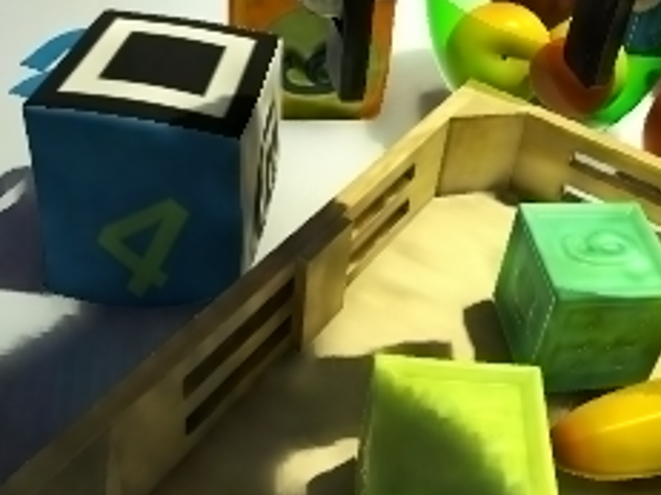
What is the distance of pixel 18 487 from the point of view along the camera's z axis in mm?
222

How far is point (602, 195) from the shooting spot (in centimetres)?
37.2

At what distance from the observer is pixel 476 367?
24.9cm

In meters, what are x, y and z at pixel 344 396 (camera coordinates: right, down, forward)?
(0.006, 0.055, 0.305)

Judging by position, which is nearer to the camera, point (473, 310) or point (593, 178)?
point (473, 310)

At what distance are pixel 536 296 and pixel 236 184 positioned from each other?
0.121 meters

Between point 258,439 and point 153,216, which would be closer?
point 258,439

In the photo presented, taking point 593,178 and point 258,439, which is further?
point 593,178

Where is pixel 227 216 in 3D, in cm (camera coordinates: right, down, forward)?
(-3.8, -1.2, 31.8)

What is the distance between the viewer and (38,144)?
1.012ft

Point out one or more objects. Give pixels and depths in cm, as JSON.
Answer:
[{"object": "yellow green block", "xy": [467, 433], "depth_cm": 23.3}, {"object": "large patterned toy cube", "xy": [121, 207], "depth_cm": 31.6}]

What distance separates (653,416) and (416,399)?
90 millimetres

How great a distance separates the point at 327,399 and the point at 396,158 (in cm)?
10.2

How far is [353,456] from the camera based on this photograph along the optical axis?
28.7cm

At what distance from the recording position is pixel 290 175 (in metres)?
0.409

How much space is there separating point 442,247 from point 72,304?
0.509 feet

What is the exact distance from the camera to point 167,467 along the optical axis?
278 millimetres

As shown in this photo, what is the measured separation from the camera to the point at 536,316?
0.296m
